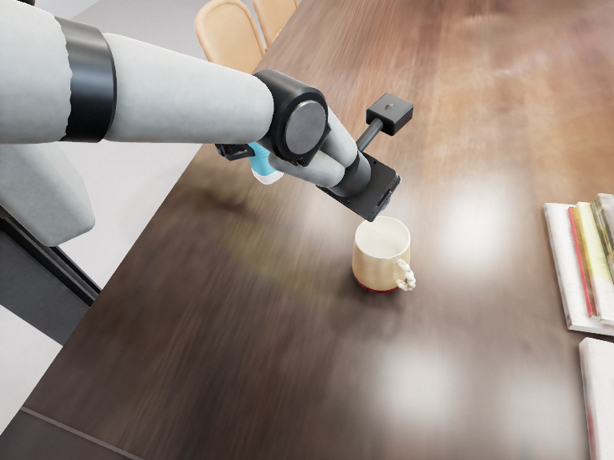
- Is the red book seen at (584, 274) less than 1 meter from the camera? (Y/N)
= Y.
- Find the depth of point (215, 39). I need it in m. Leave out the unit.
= 1.526
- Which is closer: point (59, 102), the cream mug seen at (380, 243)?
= point (59, 102)
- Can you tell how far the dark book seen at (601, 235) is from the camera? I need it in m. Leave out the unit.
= 0.569
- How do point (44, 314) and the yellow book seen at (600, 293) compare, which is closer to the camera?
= yellow book seen at (600, 293)
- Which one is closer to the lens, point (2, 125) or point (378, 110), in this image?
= point (2, 125)
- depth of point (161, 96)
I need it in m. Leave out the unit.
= 0.215
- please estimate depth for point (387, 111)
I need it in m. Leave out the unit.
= 0.435
